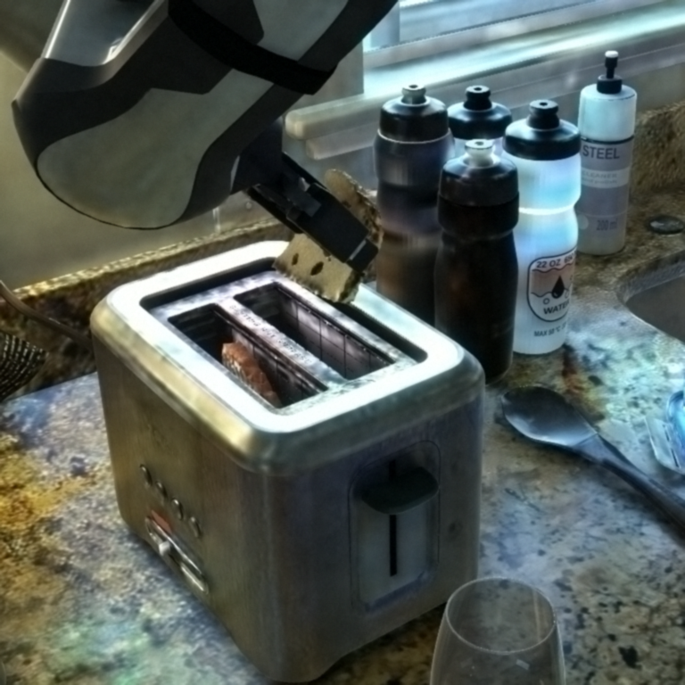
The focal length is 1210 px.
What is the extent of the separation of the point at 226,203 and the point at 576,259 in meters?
0.404

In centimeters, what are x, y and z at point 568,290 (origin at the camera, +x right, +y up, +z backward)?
(21.2, 4.9, -113.6)

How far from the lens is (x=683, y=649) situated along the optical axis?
81.8 cm

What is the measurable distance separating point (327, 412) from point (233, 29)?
0.339 meters

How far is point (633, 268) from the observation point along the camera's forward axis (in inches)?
51.61

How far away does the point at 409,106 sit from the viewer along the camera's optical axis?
1051 mm

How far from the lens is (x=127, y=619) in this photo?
859mm

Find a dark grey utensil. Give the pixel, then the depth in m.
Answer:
(556,425), 1.050 m

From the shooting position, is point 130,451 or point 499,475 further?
point 499,475

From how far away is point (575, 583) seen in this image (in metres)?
0.878

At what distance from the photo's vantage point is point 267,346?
2.726 feet

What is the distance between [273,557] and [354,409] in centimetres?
10.3

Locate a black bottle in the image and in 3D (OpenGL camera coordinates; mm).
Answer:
[490, 300], at (129, 37, -1059)

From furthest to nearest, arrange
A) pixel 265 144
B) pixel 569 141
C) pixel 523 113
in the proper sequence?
pixel 523 113
pixel 569 141
pixel 265 144

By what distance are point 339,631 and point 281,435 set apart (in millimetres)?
155

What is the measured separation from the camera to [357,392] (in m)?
0.746

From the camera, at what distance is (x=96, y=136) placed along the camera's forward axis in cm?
49.0

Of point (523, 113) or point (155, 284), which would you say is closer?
point (155, 284)

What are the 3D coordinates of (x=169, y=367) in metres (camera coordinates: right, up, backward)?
(-0.111, -0.016, -0.778)

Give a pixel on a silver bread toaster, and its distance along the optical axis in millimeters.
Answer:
[259,517], 722 millimeters
